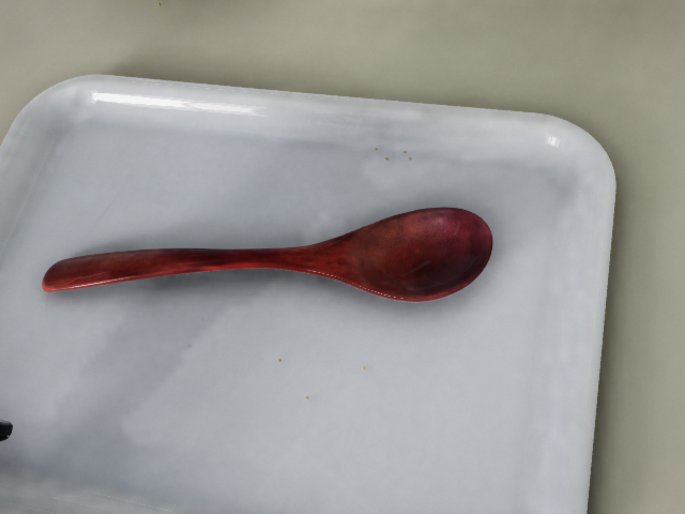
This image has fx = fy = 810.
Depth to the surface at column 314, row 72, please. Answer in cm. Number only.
36.9
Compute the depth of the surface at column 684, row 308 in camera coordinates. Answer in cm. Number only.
28.8
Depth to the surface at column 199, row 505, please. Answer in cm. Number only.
27.6
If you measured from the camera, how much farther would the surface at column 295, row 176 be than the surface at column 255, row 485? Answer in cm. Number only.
6.1
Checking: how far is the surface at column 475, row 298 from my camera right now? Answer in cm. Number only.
29.8
